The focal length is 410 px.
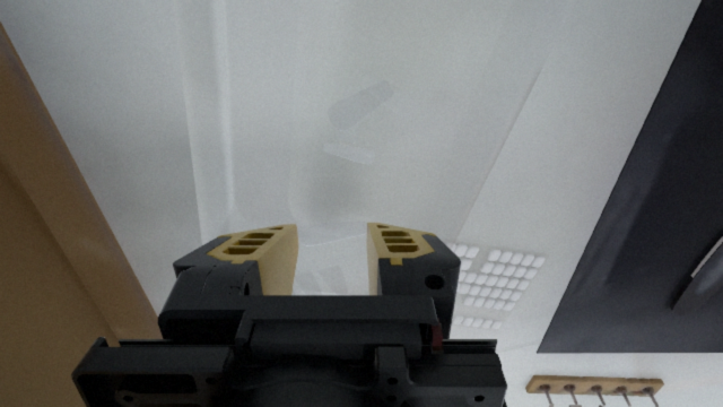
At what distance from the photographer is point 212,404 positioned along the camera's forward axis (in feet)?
0.310

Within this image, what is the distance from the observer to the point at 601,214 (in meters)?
0.243

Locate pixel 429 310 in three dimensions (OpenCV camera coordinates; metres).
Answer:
(0.017, 0.027, 0.102)

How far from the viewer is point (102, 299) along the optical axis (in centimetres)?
28.5

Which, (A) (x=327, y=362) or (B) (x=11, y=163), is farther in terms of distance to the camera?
(B) (x=11, y=163)

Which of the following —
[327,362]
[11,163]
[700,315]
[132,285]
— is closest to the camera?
[327,362]

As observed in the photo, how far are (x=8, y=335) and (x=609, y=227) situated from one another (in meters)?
0.346

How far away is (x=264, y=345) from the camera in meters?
0.095

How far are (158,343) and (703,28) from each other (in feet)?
0.785

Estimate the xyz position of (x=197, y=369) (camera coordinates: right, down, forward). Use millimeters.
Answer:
(-36, 36, 89)

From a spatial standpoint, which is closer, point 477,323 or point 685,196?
point 685,196

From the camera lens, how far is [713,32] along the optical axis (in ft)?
0.586

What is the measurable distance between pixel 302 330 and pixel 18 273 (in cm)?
21.6

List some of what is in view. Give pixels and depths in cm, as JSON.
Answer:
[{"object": "wooden strip", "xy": [635, 383], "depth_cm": 35.5}]

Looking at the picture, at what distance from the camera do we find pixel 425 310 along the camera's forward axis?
0.334ft

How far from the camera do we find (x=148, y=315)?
0.297 meters

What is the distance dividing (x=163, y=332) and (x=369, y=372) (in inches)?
2.16

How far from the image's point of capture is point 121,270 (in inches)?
10.53
